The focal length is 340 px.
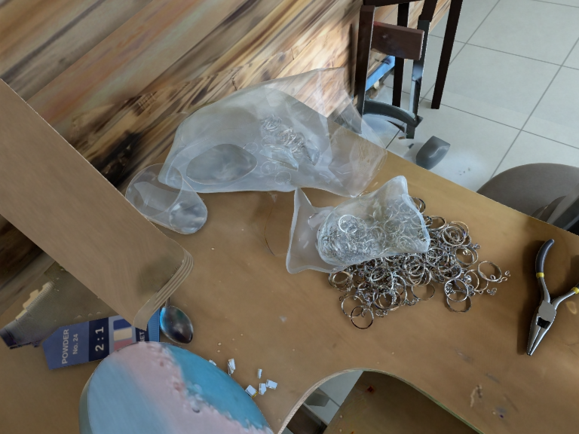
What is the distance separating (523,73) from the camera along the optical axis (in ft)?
4.746

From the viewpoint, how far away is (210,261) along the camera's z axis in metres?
0.452

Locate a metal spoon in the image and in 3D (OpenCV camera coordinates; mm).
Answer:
(175, 318), at (-138, 122, 412)

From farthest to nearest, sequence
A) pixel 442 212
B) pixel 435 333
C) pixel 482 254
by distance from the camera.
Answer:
pixel 442 212
pixel 482 254
pixel 435 333

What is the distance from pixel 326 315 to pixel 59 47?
561 mm

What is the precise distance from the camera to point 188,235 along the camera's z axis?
480 millimetres

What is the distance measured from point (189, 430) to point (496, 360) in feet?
0.945

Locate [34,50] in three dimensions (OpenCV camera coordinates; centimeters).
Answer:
(-37.6, -24.6, 50.3)

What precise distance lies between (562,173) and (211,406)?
41.19 inches

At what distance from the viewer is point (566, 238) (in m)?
0.373

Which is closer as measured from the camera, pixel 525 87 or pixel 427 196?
pixel 427 196

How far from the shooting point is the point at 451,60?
1570 mm

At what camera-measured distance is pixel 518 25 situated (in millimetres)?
1590

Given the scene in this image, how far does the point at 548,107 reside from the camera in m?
1.339

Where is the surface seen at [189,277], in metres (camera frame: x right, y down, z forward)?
(-0.131, 0.079, 0.447)

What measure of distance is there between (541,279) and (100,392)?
0.415 metres

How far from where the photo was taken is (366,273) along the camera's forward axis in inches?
15.41

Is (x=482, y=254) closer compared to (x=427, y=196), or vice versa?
(x=482, y=254)

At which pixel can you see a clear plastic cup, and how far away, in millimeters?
(173, 212), 421 millimeters
